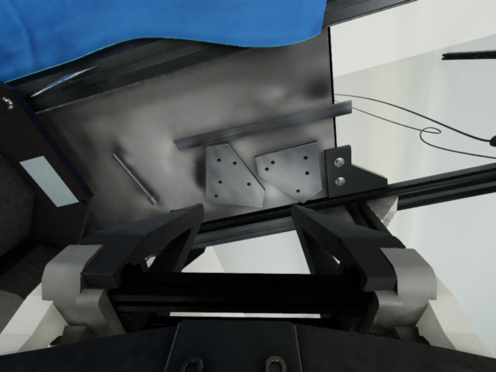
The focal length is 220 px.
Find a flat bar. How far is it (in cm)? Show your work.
Position in the image: (283, 120)
Opposite edges: (175, 145), (351, 106)
Size in the image = √((351 - 175)² + (145 - 106)²) = 180 px
True size ≈ 15.7 cm
Depth = focal length · true size / size in the image = 220 · 15.7 / 180 = 19.2 cm
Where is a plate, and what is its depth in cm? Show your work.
Position in the image: (227, 169)
Opposite edges: (205, 175), (254, 175)
Size in the image = 254 - 205 = 49 px
True size ≈ 4.7 cm
Depth = focal length · true size / size in the image = 220 · 4.7 / 49 = 21.1 cm
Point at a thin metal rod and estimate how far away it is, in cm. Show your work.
Position in the image: (153, 198)
Opposite edges: (113, 154), (156, 203)
Size in the image = √((156 - 113)² + (203 - 154)²) = 65 px
True size ≈ 6.0 cm
Depth = focal length · true size / size in the image = 220 · 6.0 / 65 = 20.3 cm
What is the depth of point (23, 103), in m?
0.14
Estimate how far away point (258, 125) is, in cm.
18.9
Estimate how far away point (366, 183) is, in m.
0.22
